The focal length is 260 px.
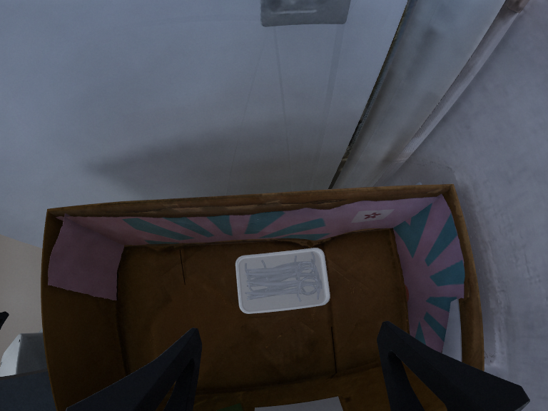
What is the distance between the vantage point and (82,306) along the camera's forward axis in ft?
0.58

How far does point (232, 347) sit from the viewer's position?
21.7cm

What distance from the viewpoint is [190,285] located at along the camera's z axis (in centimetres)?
23.6

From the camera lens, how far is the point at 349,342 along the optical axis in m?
0.22

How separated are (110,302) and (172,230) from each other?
112mm

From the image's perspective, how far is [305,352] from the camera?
21.5 cm

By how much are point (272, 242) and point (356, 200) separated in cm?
10.6

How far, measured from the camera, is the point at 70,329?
0.512 feet

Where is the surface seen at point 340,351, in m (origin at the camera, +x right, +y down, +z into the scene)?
(0.063, 0.139, 0.215)

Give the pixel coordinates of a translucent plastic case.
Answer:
(299, 286)

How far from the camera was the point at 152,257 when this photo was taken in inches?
9.62

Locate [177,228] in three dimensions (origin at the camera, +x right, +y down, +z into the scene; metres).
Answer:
(-0.076, 0.018, 0.195)

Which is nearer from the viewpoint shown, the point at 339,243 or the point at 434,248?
the point at 434,248

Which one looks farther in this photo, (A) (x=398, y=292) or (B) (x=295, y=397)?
(A) (x=398, y=292)

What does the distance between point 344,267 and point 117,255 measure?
0.745 feet

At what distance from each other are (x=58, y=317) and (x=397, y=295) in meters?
0.31

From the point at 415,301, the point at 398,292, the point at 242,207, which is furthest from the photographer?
the point at 398,292

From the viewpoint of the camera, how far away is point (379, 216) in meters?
0.20
